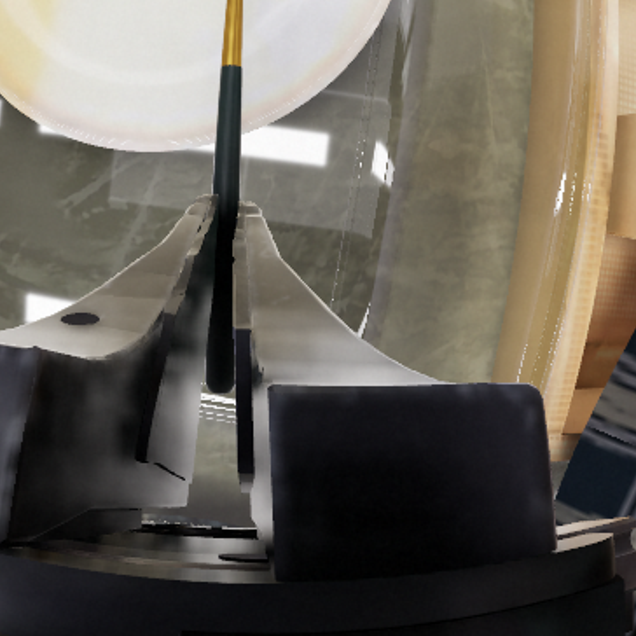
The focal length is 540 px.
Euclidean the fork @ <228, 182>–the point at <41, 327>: 83 mm
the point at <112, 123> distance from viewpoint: 195 mm
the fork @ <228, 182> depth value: 137 mm
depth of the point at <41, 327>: 64 mm
